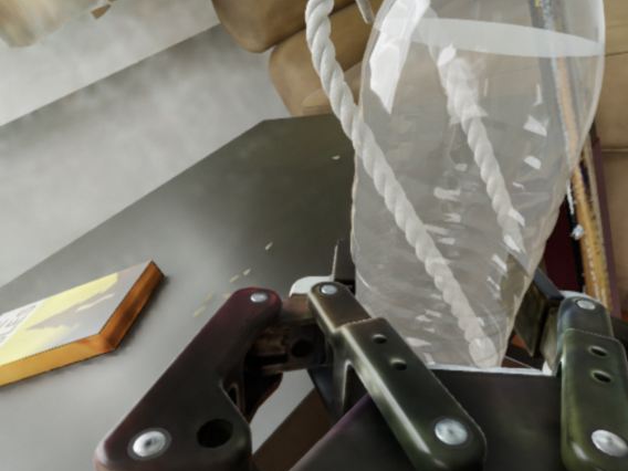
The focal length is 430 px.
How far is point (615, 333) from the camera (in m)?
0.118
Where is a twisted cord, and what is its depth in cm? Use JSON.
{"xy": [316, 13], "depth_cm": 21.2}
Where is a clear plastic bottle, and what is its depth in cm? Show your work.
Location: (457, 213)
Opposite edges: (356, 133), (580, 156)
Apparent span = sqrt((580 - 356)**2 + (156 - 133)**2) = 225 px
Real span ~ 5.6 cm
Distance = focal length * real span / apparent span = 430 * 5.6 / 225 = 10.7 cm
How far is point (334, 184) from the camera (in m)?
0.414
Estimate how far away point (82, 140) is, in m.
0.953
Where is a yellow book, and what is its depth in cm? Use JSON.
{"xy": [86, 310], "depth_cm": 35.2}
